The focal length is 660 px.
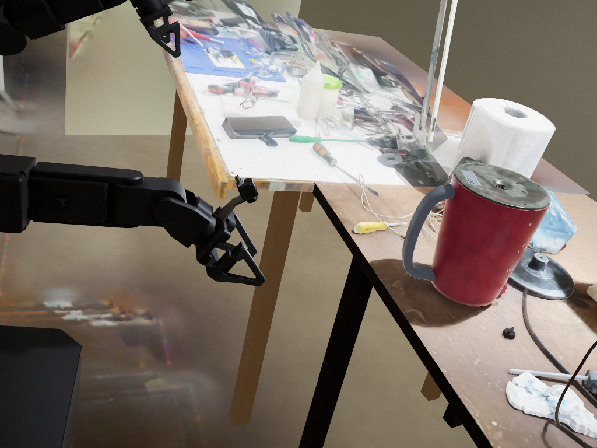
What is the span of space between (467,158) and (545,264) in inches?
11.38

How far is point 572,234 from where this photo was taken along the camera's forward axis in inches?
53.34

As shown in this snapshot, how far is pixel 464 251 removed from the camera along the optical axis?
1048mm

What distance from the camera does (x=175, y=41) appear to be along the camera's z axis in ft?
4.720

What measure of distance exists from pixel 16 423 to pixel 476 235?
42.66 inches

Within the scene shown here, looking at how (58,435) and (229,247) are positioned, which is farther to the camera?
(58,435)

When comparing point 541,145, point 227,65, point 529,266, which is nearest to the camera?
point 529,266

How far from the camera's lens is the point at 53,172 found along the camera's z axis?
910 mm

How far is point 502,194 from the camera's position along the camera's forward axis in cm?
101.6

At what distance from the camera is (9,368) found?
1.586 metres

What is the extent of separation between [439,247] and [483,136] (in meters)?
0.383

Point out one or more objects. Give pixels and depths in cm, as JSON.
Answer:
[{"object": "red container", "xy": [476, 238], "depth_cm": 102.7}, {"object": "white squeeze bottle", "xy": [313, 97], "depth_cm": 171.8}, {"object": "yellow screwdriver", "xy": [359, 228], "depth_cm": 124.3}, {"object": "crumpled white paper towel", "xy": [521, 385], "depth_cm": 93.8}]

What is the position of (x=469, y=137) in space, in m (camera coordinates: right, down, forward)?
(0.366, -0.186, 1.406)

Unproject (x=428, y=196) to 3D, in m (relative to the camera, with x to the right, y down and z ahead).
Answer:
(0.210, -0.045, 1.058)

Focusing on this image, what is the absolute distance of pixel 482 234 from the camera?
1019 mm

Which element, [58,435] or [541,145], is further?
[58,435]

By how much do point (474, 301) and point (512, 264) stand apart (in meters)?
0.089

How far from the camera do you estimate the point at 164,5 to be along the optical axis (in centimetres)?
142.5
